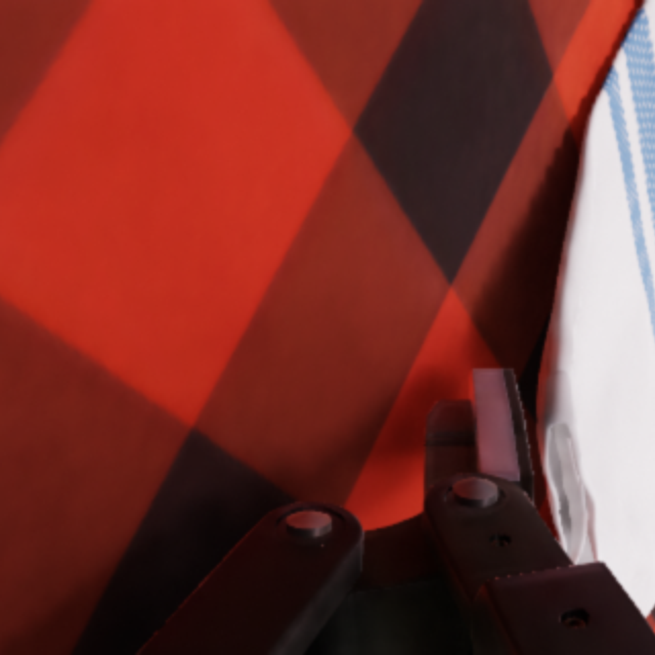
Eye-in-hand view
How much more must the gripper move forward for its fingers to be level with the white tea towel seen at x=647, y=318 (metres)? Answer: Approximately 0.077 metres.
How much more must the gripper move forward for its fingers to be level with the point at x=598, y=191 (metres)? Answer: Approximately 0.040 metres.
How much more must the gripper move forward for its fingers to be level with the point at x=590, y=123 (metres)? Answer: Approximately 0.032 metres.
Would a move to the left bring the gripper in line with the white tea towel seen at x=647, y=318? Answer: no
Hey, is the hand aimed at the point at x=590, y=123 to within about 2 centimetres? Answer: no
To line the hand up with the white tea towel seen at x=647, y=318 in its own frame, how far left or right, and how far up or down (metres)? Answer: 0.020 metres right and 0.012 metres down.
